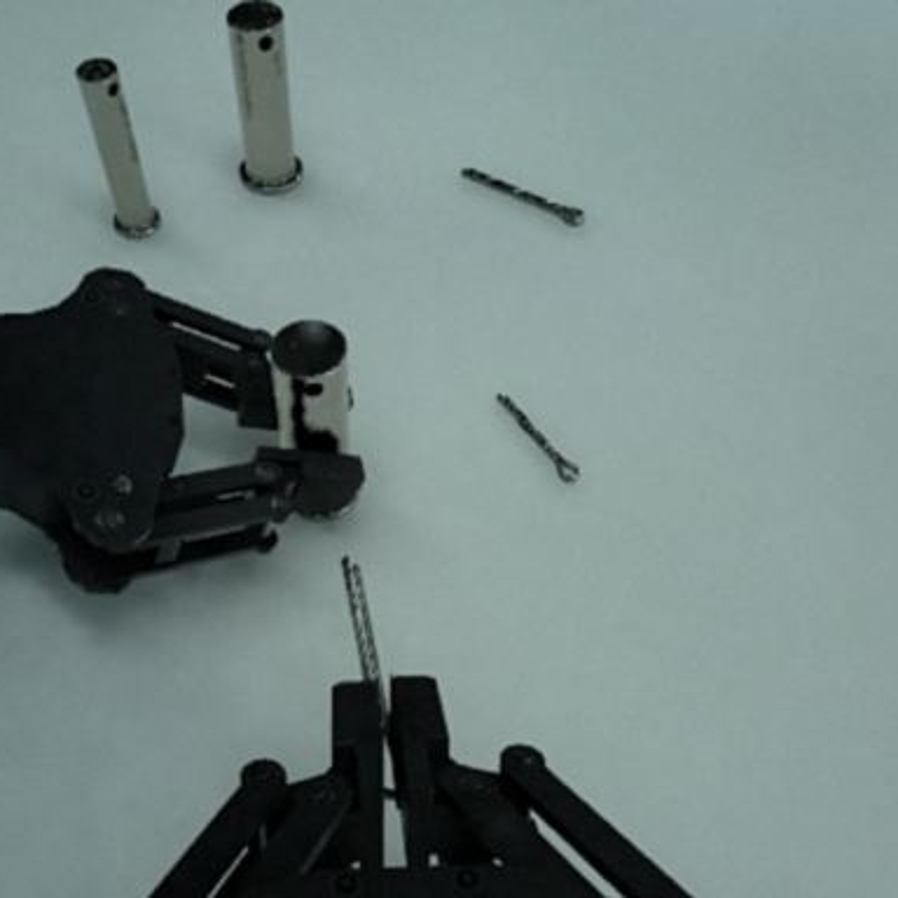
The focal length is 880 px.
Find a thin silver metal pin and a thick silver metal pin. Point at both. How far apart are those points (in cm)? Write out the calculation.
Thin silver metal pin: pixel (94, 78), depth ≈ 28.2 cm
Thick silver metal pin: pixel (270, 64), depth ≈ 30.3 cm
Difference across the image ≈ 5.7 cm
Depth difference = 30.3 − 28.2 = 2.1 cm
Total distance = √(difference across the image² + depth difference²) = √(5.7² + 2.1²) = 6.1 cm
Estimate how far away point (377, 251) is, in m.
0.33
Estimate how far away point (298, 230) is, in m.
0.34
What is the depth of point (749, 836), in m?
0.21
